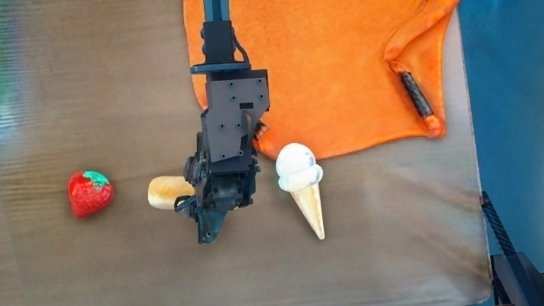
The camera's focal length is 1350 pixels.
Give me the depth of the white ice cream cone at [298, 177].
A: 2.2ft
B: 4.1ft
B
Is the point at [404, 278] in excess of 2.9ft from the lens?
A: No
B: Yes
B
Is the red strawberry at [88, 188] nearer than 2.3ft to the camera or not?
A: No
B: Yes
A
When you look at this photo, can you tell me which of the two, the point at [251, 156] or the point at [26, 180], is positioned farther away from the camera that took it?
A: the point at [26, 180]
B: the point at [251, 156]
A
